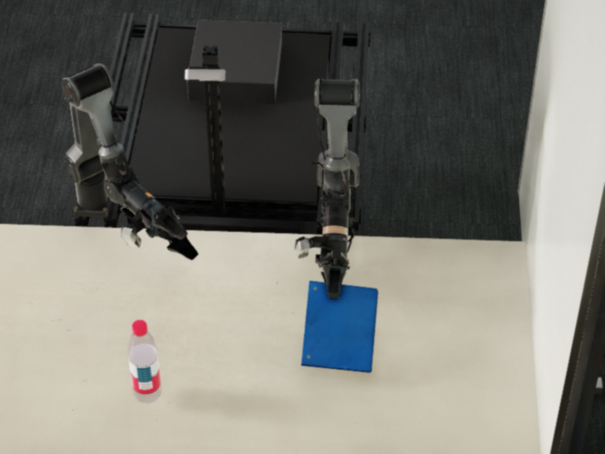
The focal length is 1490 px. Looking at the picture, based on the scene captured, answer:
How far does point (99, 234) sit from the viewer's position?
11.732 ft

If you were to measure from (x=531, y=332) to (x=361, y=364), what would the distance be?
0.415 m

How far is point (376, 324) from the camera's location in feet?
11.079

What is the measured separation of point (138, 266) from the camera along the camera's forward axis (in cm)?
350.2

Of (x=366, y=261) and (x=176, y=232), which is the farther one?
(x=366, y=261)

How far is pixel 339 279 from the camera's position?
327.1 cm

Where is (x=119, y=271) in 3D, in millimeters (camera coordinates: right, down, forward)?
(-430, 104, 3491)

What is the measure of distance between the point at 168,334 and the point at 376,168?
1633mm

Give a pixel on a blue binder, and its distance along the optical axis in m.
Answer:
(336, 330), 3.248 m

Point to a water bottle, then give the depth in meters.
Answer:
(142, 390), 3.178 meters

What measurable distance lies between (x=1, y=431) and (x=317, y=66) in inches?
55.34

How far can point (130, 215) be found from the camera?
3.913 m

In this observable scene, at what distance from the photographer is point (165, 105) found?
12.865 ft

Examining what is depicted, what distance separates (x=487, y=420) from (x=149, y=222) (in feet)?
2.811

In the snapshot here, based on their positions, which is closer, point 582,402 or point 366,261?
point 582,402

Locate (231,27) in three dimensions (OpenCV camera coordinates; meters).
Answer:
(-0.192, -0.543, 4.042)

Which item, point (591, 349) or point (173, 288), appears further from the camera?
point (173, 288)

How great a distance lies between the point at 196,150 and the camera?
379.9 centimetres

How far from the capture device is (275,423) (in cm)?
318.1
